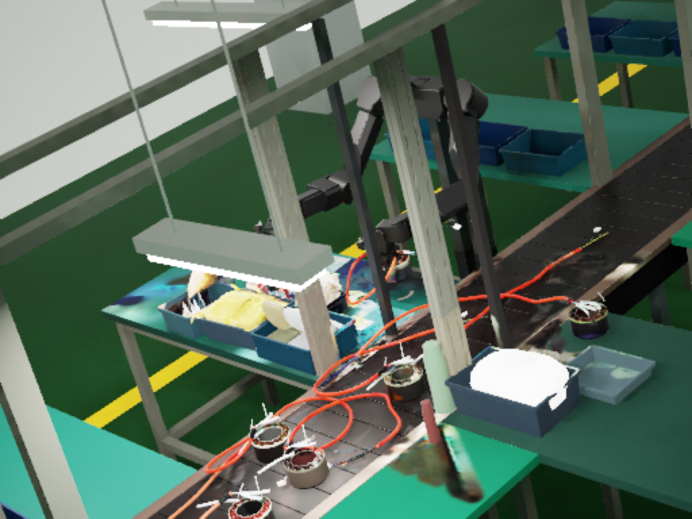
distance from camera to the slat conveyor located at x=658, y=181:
5.12 m.
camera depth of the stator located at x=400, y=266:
4.74 m.
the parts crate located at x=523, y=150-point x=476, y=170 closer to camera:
Point x=476, y=170.
